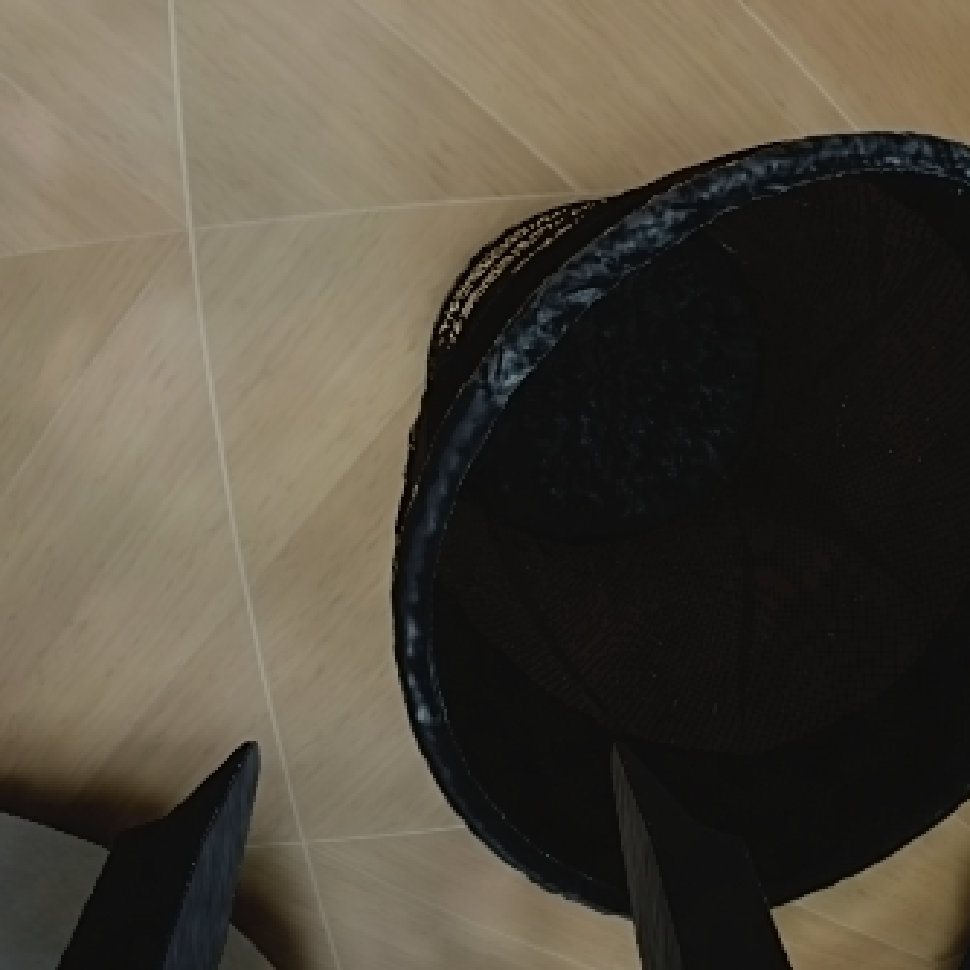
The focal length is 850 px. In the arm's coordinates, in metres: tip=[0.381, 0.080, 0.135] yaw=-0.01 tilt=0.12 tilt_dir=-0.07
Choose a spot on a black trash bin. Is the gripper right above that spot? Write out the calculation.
Black trash bin: pixel (858, 582)
Spot straight below the gripper: (412, 606)
Gap right in the image ≈ 0.194 m
Gap up in the image ≈ -0.069 m (measured parallel to the ground, though from here the point appears above the landing spot)
Image right, in the arm's axes = (cos(yaw), sin(yaw)) = (cos(-0.01), sin(-0.01)) = (1.000, -0.010)
Image up, in the arm's axes = (-sin(yaw), cos(yaw)) = (0.010, 1.000)
Move = gap right × image right + gap up × image up = 0.194 × (1.000, -0.010) + (-0.069) × (0.010, 1.000) = (0.193, -0.071) m
New position = tip + move = (0.381, 0.080) + (0.193, -0.071) = (0.574, 0.009) m
Length of the move = √(0.193² + (-0.071)²) = 0.206 m
Lined up (within 0.02 m)? 0.206 ≥ 0.02, so no
